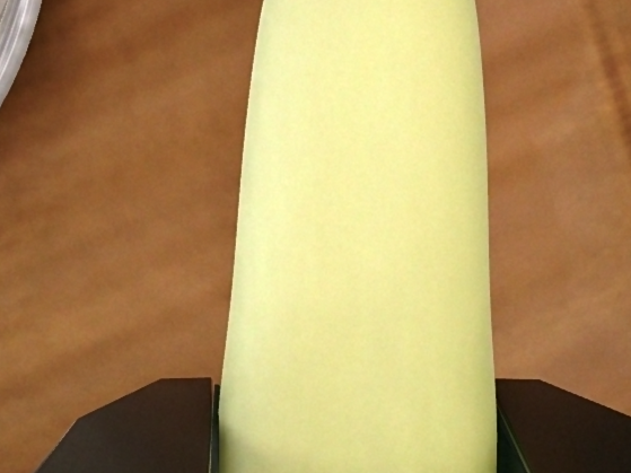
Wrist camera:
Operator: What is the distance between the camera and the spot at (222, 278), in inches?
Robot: 5.5in.
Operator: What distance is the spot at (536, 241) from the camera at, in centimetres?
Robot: 14.1cm.
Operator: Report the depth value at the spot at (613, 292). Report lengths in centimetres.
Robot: 14.6cm.
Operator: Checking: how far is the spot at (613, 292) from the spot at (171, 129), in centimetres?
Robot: 7.7cm.
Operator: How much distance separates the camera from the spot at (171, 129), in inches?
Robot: 5.1in.
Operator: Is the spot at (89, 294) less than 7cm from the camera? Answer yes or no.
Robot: No.
